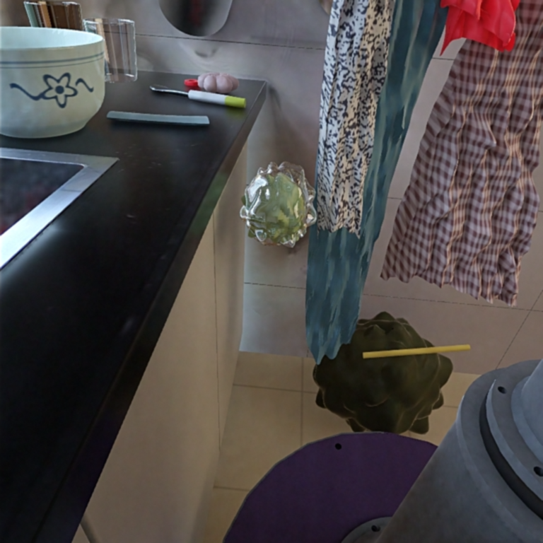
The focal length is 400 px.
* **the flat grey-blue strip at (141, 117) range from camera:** 53.0 cm
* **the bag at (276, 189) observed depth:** 54.9 cm
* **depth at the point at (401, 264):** 74.2 cm
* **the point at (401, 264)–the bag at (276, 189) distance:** 32.2 cm
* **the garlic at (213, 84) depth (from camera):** 67.9 cm
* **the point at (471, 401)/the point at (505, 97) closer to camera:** the point at (471, 401)
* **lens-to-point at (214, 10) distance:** 68.6 cm
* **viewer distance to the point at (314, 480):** 66.9 cm
